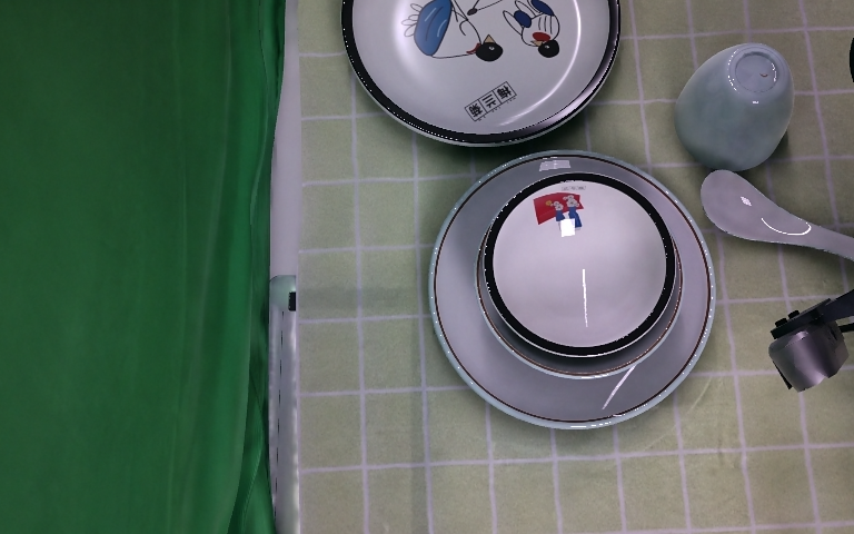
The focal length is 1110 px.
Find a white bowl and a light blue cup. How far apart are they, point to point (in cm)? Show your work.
White bowl: at (558, 294), depth ≈ 69.2 cm
Light blue cup: at (726, 116), depth ≈ 68.4 cm
Difference in the image plane ≈ 15.0 cm
Depth difference = 69.2 − 68.4 = 0.8 cm
Straight-line distance = √(difference in the image plane² + depth difference²) = √(15.0² + 0.8²) = 15.0 cm
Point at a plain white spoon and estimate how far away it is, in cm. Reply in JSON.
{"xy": [735, 195], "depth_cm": 72.1}
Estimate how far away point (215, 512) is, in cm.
59.6
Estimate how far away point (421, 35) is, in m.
0.761
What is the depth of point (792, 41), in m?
0.760
